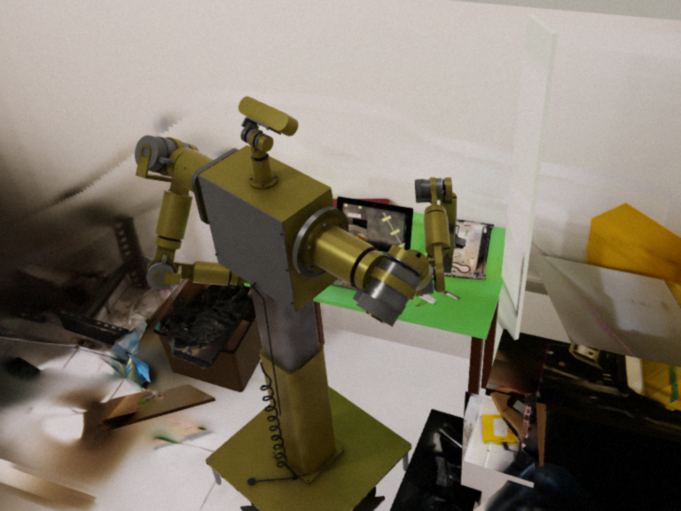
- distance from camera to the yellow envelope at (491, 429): 2.4 metres.
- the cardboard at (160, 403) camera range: 3.1 metres.
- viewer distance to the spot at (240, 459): 2.6 metres.
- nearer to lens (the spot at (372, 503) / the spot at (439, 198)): The spot at (439, 198).
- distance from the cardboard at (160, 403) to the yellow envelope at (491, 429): 1.4 metres.
